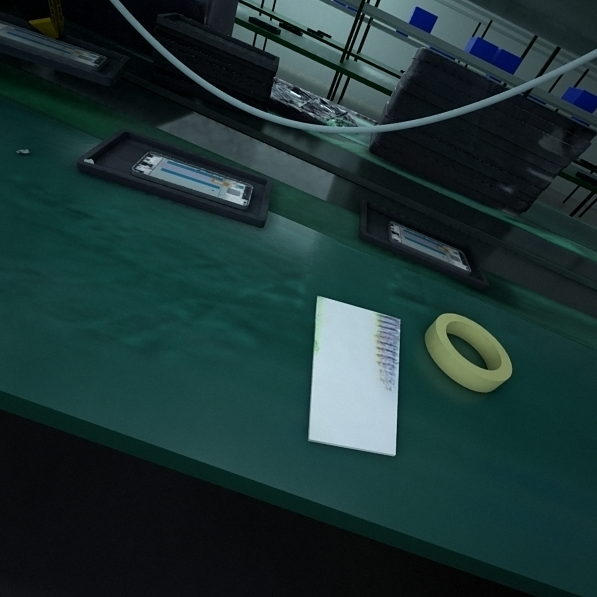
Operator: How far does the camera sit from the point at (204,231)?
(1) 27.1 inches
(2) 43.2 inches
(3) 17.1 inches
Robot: (3)
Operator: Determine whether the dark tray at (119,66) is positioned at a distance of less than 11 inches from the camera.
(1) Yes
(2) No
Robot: (2)
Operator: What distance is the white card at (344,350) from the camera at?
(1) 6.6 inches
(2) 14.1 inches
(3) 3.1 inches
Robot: (2)
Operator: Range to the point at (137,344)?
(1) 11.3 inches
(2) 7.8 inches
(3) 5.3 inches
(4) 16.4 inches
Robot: (1)
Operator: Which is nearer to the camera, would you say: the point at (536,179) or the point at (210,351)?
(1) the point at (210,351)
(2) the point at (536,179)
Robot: (1)
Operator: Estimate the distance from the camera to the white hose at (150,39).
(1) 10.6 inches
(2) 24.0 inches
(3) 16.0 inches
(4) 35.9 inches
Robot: (3)
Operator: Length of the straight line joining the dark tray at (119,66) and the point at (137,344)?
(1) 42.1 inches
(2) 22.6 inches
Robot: (2)
